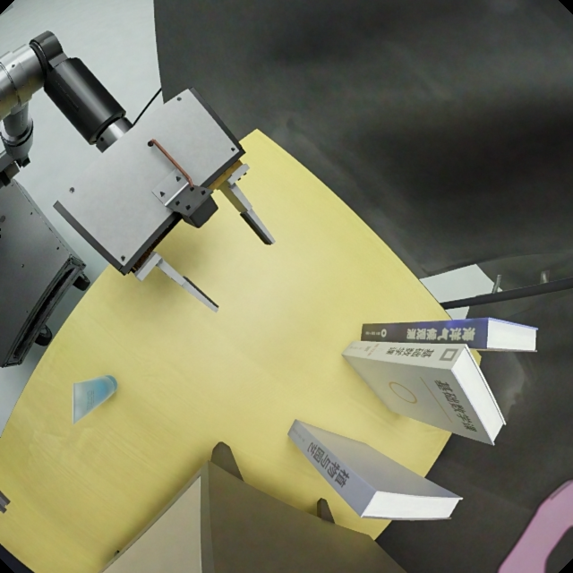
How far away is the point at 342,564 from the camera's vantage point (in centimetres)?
18.0

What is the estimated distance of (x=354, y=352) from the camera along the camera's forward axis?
0.425 metres

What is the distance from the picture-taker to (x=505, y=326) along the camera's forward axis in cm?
24.0

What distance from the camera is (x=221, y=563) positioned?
0.367 ft

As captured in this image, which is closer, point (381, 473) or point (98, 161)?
point (98, 161)

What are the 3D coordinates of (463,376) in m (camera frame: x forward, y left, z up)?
(0.234, -0.186, -0.095)

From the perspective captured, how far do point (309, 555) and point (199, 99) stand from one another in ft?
1.454

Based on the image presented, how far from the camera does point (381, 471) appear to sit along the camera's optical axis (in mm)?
267

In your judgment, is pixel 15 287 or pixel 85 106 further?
pixel 15 287

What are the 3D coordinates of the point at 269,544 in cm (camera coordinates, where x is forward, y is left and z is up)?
(16.7, 1.5, -23.4)

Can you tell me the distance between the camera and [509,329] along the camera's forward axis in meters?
0.243

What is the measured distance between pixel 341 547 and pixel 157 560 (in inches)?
8.59

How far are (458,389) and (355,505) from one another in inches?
6.26

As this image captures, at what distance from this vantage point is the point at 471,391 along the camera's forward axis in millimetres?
235

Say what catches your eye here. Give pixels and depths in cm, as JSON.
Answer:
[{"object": "white book", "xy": [455, 406], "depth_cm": 26.1}, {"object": "lilac grey book", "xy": [392, 482], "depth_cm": 23.1}]

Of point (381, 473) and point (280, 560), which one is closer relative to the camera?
point (280, 560)

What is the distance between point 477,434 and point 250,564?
306mm

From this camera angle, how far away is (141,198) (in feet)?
0.602
